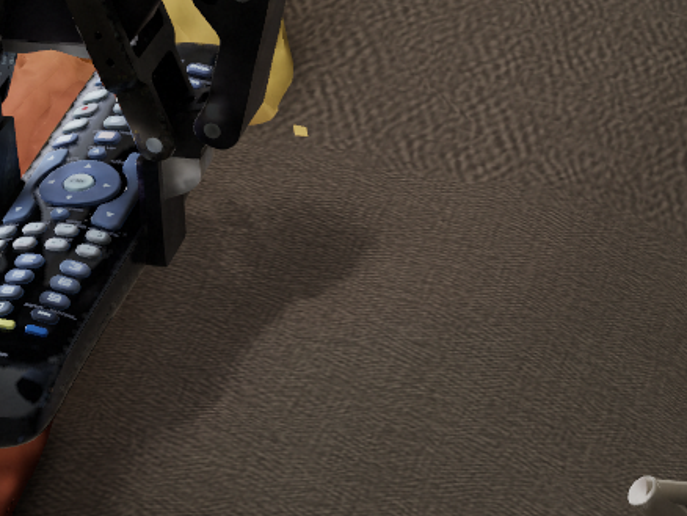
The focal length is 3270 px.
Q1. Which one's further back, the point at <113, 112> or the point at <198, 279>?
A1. the point at <198, 279>

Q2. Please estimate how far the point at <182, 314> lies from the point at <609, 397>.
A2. roughly 20 cm

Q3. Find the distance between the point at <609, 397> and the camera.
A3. roughly 147 cm

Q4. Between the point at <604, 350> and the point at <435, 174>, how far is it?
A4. roughly 15 cm

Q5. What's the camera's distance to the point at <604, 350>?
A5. roughly 150 cm

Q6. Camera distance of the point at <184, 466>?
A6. roughly 142 cm

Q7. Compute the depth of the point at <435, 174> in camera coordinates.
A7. roughly 161 cm

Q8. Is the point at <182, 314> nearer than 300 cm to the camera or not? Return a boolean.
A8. true

